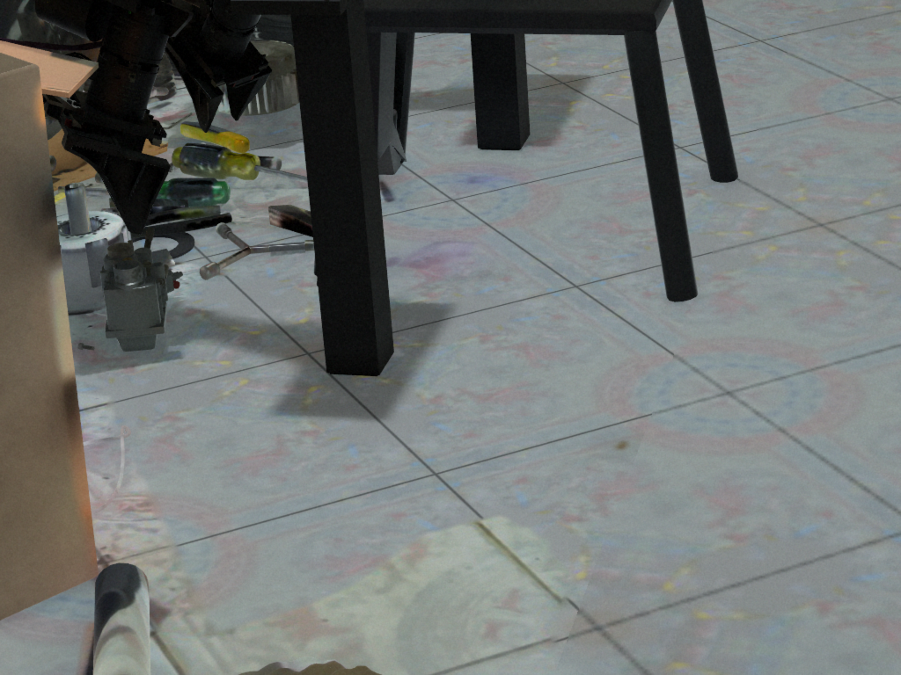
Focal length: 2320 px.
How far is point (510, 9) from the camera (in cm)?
224.5
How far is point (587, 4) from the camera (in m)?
2.24
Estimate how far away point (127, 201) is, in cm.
218.5
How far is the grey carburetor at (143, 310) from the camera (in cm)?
232.0
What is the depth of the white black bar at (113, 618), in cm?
172.9
